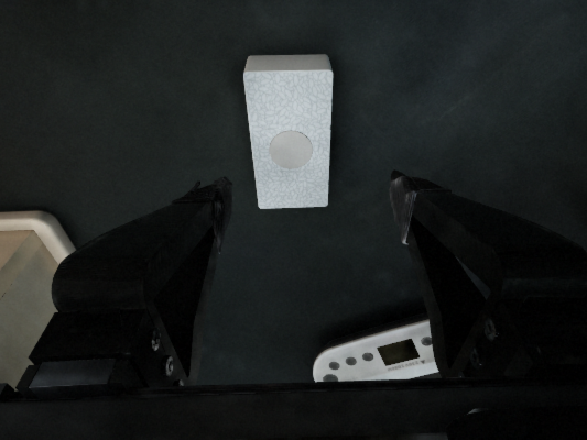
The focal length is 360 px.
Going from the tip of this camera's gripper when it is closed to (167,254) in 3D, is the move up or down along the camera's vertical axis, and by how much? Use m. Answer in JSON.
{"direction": "down", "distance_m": 0.025}

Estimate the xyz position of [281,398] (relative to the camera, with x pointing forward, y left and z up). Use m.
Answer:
(0.064, 0.002, -0.032)

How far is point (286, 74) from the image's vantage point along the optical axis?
0.142m

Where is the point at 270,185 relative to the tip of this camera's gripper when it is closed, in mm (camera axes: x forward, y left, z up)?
(27, 18, 1)

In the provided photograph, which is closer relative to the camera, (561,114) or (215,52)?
(215,52)

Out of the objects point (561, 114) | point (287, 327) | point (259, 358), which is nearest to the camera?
point (561, 114)

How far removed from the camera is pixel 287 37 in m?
0.153

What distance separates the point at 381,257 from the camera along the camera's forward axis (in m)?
0.245

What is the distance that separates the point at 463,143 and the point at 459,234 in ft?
0.380

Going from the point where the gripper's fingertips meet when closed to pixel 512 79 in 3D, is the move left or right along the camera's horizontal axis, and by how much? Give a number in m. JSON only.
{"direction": "right", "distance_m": 0.096}

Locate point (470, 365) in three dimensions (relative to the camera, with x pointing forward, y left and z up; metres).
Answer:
(0.092, -0.047, -0.038)

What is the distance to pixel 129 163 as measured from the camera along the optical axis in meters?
0.193

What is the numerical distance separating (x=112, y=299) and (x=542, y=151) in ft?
0.706

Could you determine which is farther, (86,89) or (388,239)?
(388,239)

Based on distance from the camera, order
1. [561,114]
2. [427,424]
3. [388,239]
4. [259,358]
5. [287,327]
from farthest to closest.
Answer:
[259,358] > [287,327] > [388,239] > [561,114] > [427,424]

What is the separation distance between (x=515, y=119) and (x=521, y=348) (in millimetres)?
151

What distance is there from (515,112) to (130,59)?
185 mm

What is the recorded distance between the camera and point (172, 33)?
15.2 centimetres

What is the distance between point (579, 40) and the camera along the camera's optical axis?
0.154m

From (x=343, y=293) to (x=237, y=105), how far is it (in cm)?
16.1

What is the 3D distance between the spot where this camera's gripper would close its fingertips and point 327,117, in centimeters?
3.0

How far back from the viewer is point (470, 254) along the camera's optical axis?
8.7cm

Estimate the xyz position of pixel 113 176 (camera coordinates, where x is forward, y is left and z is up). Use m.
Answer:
(0.199, 0.098, 0.024)

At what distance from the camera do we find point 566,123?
7.11 inches

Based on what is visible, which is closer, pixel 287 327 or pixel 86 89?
pixel 86 89

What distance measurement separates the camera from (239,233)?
22.8cm

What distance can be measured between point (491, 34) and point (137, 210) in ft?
0.667
